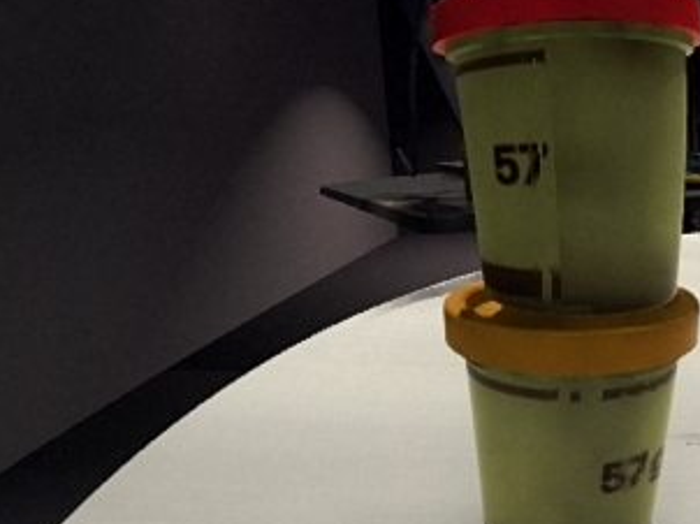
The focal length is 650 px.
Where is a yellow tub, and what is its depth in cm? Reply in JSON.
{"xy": [538, 448], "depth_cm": 11.3}
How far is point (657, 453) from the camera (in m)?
0.117
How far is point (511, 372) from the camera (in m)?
0.110
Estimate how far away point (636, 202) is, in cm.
9.8
